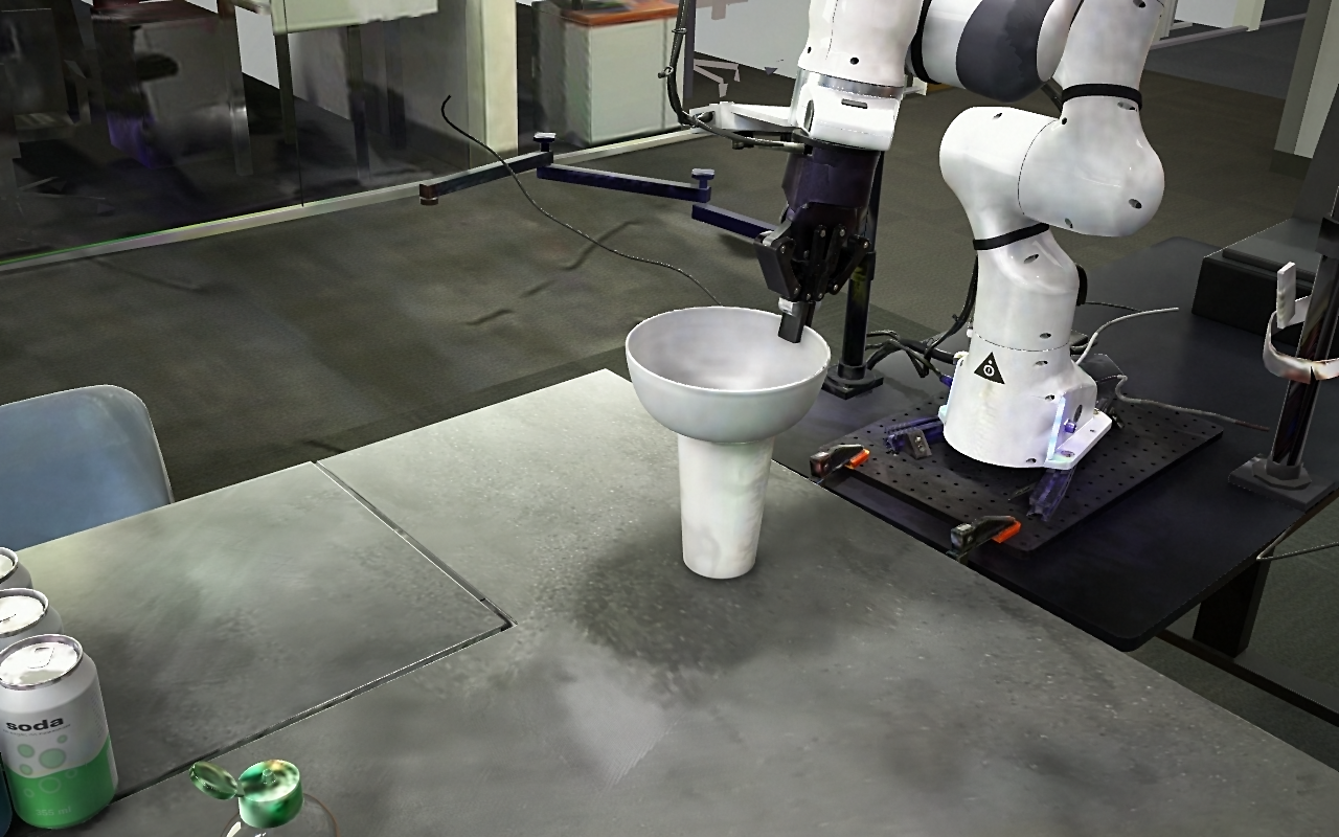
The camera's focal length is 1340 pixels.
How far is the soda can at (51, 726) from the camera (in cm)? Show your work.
Actual size ≈ 12.9 cm
Opposite edges: (33, 636), (71, 826)
Size in the image = √((71 − 33)² + (826 − 636)²) = 194 px
Distance = focal length × actual size / size in the image = 1340 × 12.9 / 194 = 89.1 cm
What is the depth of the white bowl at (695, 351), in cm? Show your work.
Actual size ≈ 15.9 cm
Opposite edges: (629, 375), (826, 375)
Size in the image = 826 − 629 = 197 px
Distance = focal length × actual size / size in the image = 1340 × 15.9 / 197 = 108.2 cm
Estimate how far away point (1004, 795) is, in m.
0.960
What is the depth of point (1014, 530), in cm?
147.4
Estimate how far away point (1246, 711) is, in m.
2.594
